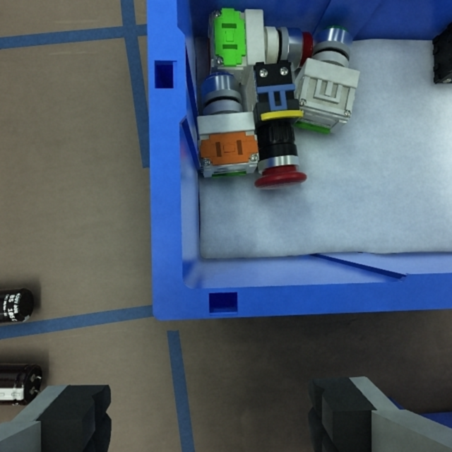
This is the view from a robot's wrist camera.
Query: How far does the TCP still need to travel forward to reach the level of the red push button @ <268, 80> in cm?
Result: 11.8
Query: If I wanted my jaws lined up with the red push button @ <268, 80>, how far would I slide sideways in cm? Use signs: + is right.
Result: +3.6
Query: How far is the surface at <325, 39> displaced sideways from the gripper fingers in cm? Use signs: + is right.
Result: +7.8
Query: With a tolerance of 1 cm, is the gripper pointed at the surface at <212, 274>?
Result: Nope.
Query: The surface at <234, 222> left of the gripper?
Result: Nope.
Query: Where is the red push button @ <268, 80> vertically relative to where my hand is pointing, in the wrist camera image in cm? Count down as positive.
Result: -14.2
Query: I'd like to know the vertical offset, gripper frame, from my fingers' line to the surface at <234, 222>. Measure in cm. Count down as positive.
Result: -5.0
